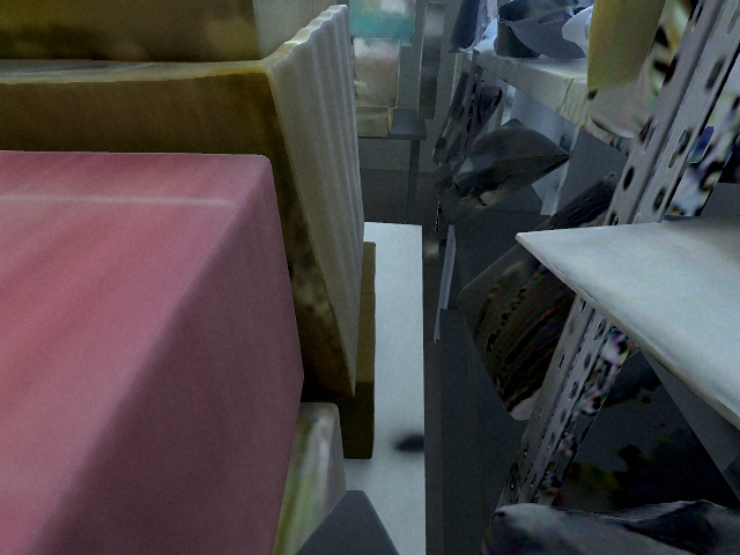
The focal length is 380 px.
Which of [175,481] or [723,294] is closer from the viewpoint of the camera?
[175,481]

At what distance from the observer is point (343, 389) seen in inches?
8.33

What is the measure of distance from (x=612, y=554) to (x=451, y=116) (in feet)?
4.723

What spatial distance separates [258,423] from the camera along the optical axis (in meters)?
0.122

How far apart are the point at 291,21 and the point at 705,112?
17.0 cm

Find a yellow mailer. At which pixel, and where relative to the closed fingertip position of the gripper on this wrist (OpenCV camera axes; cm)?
[628,94], offset (12.6, -14.0, 9.8)

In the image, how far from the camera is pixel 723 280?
130 millimetres

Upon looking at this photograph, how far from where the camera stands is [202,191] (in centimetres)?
10.7

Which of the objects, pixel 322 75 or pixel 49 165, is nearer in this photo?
pixel 49 165

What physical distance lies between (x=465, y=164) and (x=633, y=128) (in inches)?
38.37

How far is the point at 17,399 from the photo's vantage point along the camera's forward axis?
0.054 m

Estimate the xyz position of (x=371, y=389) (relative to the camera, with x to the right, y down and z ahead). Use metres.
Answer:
(0.001, 0.072, 0.247)

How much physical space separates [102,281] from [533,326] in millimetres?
336

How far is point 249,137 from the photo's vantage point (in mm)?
132

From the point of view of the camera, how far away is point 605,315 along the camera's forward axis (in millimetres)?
118

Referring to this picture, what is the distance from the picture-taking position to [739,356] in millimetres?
101

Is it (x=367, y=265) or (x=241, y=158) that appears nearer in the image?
(x=241, y=158)

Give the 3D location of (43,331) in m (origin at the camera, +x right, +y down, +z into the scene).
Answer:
(-0.055, 0.009, 0.064)
